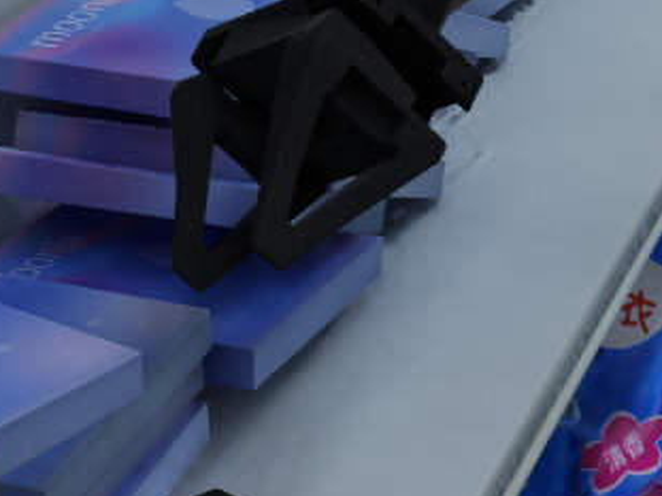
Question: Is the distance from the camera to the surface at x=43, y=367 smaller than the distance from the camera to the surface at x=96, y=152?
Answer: Yes.

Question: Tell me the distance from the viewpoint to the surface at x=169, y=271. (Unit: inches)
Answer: 45.8 inches.

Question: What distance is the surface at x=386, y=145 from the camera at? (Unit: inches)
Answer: 36.7 inches.

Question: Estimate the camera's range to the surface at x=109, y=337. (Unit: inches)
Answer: 41.7 inches.

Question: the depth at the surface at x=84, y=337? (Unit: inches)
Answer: 35.6 inches.

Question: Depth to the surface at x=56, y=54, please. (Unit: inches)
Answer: 46.3 inches.

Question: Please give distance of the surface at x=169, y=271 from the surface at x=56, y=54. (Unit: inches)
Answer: 4.3 inches.

